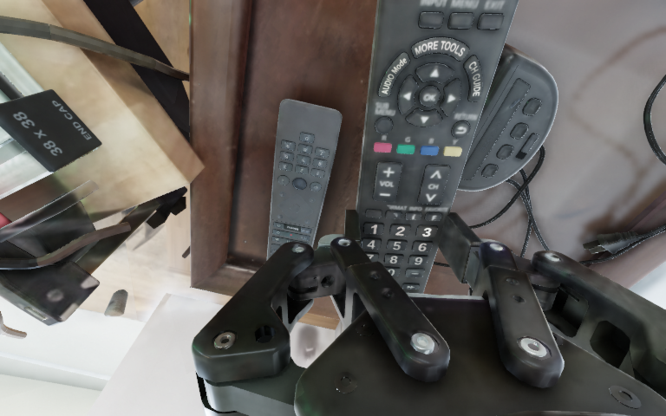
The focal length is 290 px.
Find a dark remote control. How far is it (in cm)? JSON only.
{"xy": [304, 175], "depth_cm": 23.7}
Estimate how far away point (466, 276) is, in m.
0.13
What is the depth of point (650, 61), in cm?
20.0
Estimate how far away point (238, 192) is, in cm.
27.9
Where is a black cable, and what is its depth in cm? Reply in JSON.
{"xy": [613, 246], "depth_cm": 27.0}
